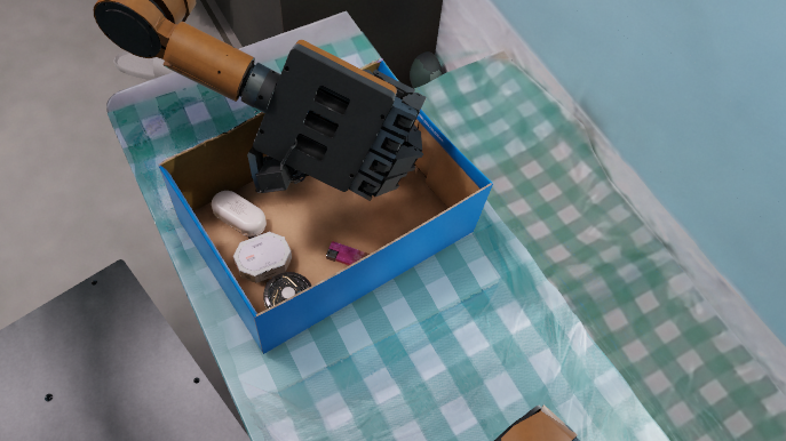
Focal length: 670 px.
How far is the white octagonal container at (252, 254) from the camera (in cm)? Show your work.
Physical size ≈ 6.8 cm
Opposite edges: (237, 267), (288, 246)
Apparent size = √((288 - 237)² + (267 - 246)²) = 55 px
Depth = focal length × physical size / apparent size = 670 × 6.8 / 55 = 82.8 cm
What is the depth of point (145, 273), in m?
1.600
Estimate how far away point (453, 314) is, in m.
0.812
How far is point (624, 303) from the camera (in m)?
1.199
